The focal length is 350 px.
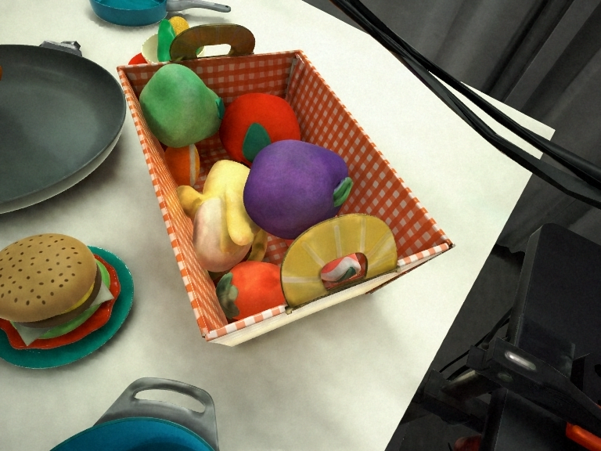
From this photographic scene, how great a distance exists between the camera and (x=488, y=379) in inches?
9.77

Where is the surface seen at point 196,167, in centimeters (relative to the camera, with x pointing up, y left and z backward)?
(5.5, 9.8, -33.6)

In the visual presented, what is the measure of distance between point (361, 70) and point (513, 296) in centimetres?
110.7

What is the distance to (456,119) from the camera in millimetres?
520

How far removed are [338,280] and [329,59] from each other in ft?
1.397

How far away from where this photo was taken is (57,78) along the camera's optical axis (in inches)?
16.73

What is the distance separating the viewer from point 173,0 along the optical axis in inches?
22.14

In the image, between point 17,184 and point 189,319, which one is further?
point 17,184

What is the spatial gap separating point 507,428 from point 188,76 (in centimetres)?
35.0

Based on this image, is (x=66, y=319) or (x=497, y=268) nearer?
(x=66, y=319)

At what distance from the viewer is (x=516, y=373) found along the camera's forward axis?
8.64 inches

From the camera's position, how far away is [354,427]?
260 millimetres

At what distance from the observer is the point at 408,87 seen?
0.553 metres

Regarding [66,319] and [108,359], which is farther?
[108,359]

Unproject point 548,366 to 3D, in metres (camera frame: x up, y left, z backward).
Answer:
(-0.088, -0.156, -0.222)

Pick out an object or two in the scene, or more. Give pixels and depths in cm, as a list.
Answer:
- purple plush fruit (296, 191): 23.3 cm
- toy hamburger (38, 298): 22.0 cm
- green plush pear (196, 111): 29.4 cm

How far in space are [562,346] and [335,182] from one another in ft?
0.733

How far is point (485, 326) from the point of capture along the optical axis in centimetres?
119.1
